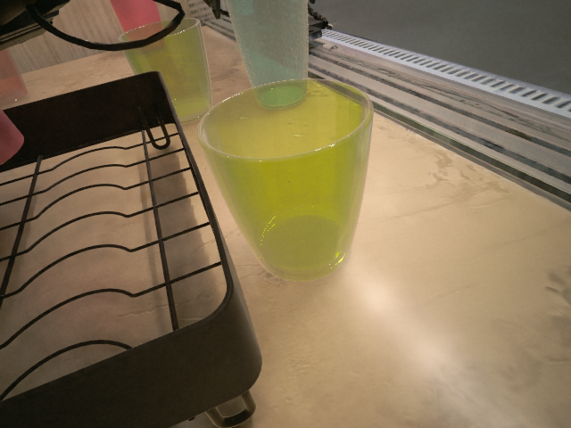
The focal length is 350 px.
the black dish rack at <92, 395> or the green clear cup at <320, 152> nearer to camera
The black dish rack.
Work out whether point <211, 372> or point <568, 235> is the more distant one.
Point <568, 235>.
Is the gap between the camera and point <272, 353> smaller than 10 centimeters?
No.
Which of point <39, 102> and point <409, 36> is at the greater distance from the camera?
Point <409, 36>.
Looking at this photo, would you say point <567, 358> is nearer to the camera than point <440, 176>?
Yes.
